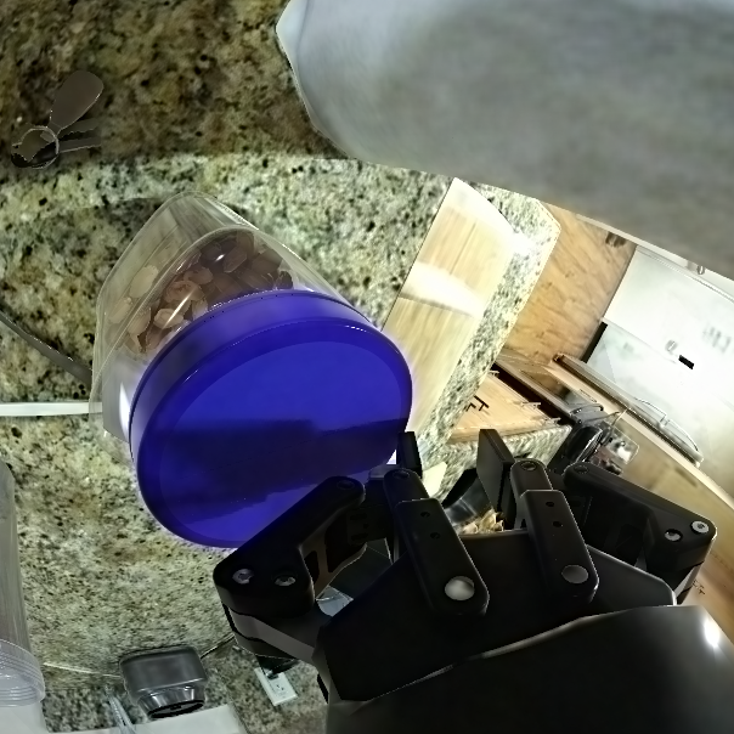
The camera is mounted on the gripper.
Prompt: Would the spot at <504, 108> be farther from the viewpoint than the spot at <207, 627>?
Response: no

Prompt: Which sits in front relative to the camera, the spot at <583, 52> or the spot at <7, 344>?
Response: the spot at <583, 52>

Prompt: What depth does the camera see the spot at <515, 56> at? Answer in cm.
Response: 8.7 cm

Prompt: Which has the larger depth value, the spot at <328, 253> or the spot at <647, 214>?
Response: the spot at <328, 253>

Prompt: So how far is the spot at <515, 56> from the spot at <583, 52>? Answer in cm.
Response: 2.6 cm

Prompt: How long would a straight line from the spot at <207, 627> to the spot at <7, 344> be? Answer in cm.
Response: 60.5 cm

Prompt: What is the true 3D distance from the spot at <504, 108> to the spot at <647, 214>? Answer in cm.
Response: 6.4 cm

